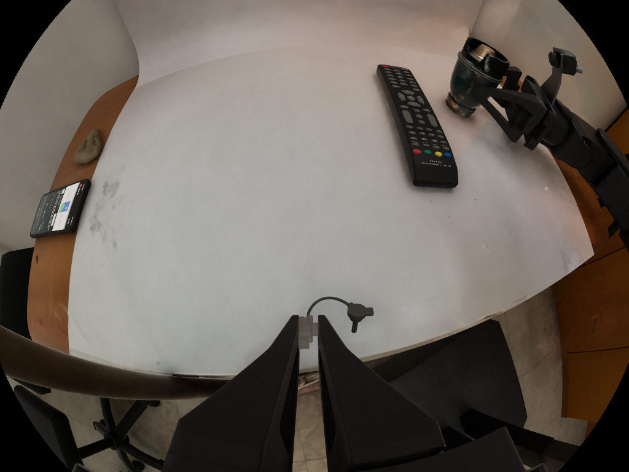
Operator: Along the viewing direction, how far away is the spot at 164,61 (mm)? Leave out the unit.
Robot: 280
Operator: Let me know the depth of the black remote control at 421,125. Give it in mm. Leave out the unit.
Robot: 198
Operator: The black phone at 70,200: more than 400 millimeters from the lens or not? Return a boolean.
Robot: false
